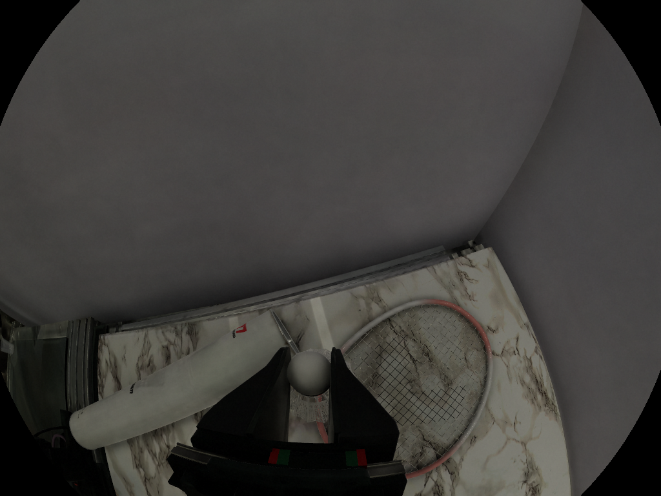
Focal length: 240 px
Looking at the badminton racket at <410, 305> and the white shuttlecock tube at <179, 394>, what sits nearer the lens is the white shuttlecock tube.
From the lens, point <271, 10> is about 8.7 centimeters away.
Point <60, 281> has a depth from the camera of 19.8 centimeters.
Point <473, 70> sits 13.5 centimeters from the camera.
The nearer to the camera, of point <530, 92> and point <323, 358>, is point <323, 358>.
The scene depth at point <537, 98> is 15.7 centimeters.
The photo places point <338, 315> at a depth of 29.9 centimeters.
